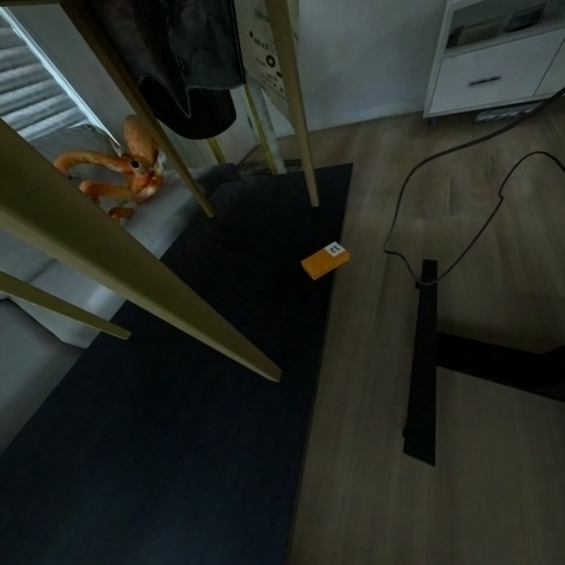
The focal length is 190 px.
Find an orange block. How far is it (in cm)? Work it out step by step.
Pixel: (324, 264)
Opposite edges: (306, 271), (344, 248)
Span in pixels = √((344 − 306)² + (271 − 248)²) = 44 px
Real span ≈ 10.0 cm
Distance from the camera = focal length × real span ÷ span in pixels = 190 × 10.0 ÷ 44 = 43.2 cm
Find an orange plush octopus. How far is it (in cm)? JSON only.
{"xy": [148, 170], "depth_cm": 90.2}
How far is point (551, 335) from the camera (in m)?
0.581
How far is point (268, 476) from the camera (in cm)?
26.2
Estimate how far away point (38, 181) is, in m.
0.083
